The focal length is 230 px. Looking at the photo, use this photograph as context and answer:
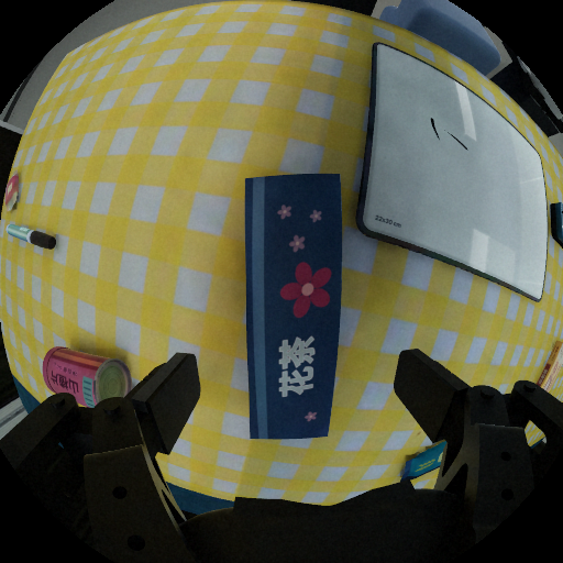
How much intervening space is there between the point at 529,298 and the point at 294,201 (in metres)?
0.31

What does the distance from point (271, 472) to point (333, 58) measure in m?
0.41

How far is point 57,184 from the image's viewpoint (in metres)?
0.14

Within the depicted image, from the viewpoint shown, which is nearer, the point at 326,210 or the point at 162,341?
the point at 326,210

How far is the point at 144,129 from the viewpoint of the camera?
0.14 meters

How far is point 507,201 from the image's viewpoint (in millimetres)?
142

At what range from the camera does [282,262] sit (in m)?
0.11

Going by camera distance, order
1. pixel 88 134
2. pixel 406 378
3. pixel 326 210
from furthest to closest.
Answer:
pixel 88 134, pixel 326 210, pixel 406 378

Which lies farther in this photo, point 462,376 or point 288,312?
point 462,376

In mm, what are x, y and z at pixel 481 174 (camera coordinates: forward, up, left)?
(140, 104, -194)

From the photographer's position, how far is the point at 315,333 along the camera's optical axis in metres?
0.12

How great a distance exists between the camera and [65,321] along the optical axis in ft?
0.51

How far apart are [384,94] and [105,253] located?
0.28 m

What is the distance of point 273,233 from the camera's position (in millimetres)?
112

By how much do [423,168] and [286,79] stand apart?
136mm

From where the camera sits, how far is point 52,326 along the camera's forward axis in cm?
15.6

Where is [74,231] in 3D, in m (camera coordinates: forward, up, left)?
(0.147, 0.048, 0.198)
